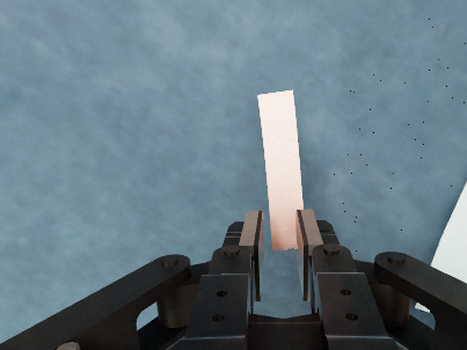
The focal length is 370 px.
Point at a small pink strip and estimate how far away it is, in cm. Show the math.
Position in the image: (286, 154)
Edge pixels: (275, 92), (290, 248)
Size in the image = √((290 − 275)² + (248 − 92)²) = 157 px
Actual size ≈ 6.6 cm
Depth = focal length × actual size / size in the image = 370 × 6.6 / 157 = 15.6 cm
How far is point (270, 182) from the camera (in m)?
0.162
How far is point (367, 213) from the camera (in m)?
0.215
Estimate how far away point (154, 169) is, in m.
0.219
